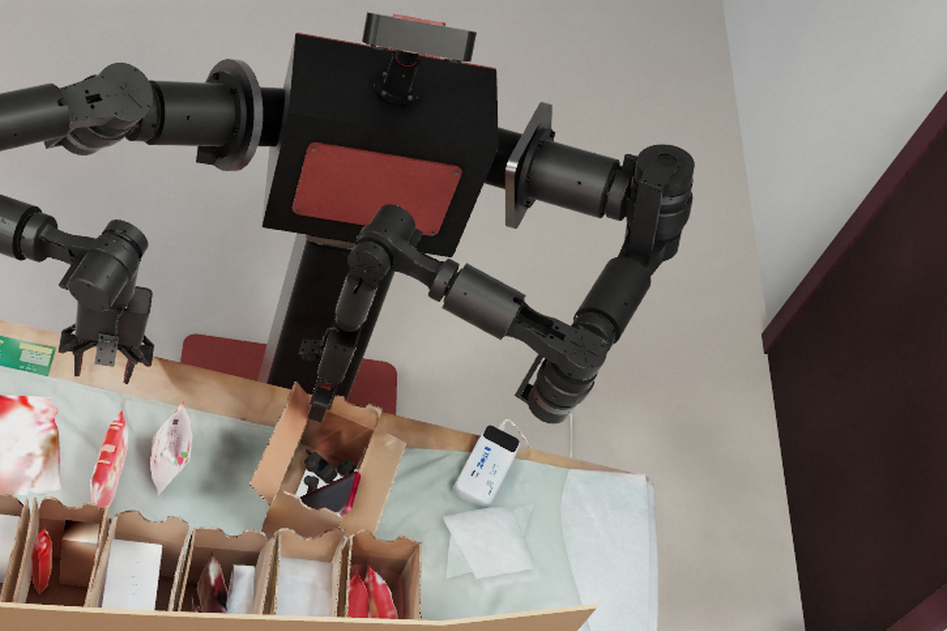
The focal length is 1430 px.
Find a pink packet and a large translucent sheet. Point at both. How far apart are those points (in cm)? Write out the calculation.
Pink packet: pixel (171, 455), depth ~ 223.3 cm
Large translucent sheet: pixel (609, 559), depth ~ 239.5 cm
Offset in the image plane ~ 73.6 cm
Depth offset = 239.5 - 223.3 = 16.2 cm
Total distance = sqrt(offset in the image plane**2 + depth offset**2) = sqrt(73.6**2 + 16.2**2) = 75.4 cm
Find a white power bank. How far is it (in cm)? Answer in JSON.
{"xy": [478, 478], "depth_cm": 240.7}
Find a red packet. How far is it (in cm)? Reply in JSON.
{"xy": [41, 565], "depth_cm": 208.3}
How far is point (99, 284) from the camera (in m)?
1.715
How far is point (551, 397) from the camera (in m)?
2.000
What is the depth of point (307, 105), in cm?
207.3
